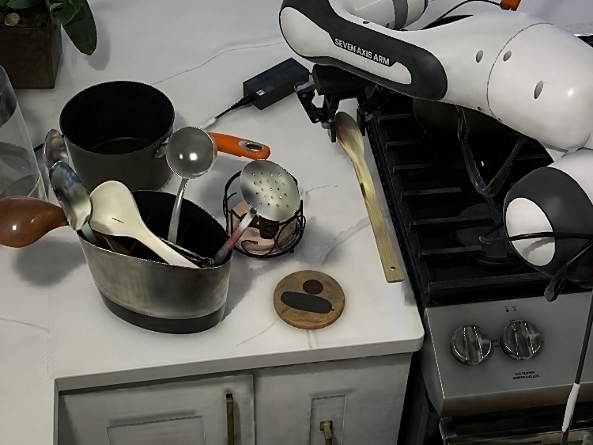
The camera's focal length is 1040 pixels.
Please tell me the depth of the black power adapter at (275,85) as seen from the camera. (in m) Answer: 1.73
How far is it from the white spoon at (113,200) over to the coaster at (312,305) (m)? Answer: 0.31
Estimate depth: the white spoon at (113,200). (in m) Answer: 1.36
